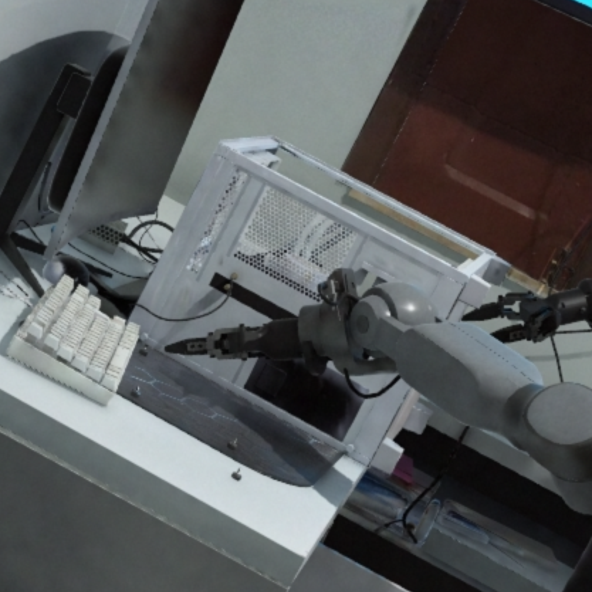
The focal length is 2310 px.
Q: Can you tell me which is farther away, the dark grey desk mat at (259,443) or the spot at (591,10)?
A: the spot at (591,10)
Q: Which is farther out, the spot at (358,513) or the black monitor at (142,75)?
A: the spot at (358,513)
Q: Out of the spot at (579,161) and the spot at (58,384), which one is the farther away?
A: the spot at (579,161)
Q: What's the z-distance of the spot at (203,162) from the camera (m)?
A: 4.11 meters
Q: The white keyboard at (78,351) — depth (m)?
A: 2.54 meters
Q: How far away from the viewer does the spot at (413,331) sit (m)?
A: 2.62 meters
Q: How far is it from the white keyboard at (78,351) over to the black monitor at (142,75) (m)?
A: 0.48 meters
